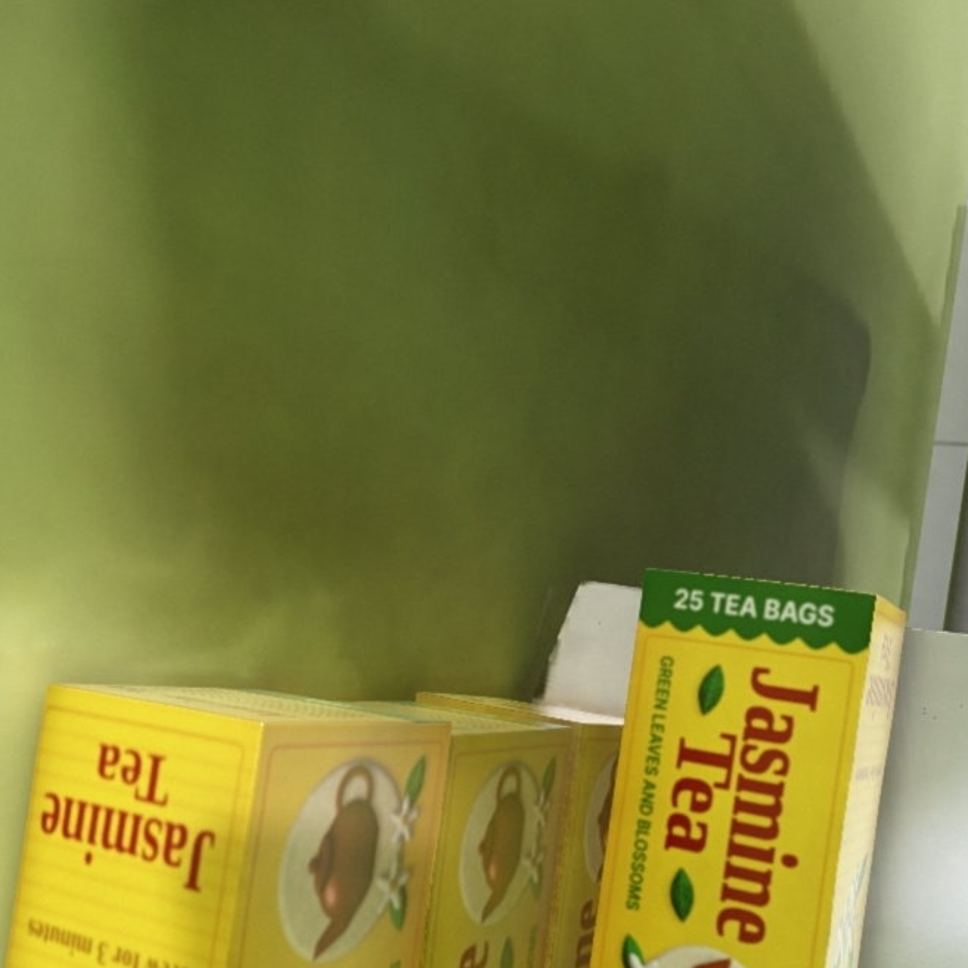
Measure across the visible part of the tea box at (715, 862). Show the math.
Physical size ≈ 7.2 cm
Edge pixels: (606, 848), (867, 883)
Apparent size = √((867 − 606)² + (883 − 848)²) = 263 px
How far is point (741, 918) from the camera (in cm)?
28.1
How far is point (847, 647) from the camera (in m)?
0.274
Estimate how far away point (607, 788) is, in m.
0.315
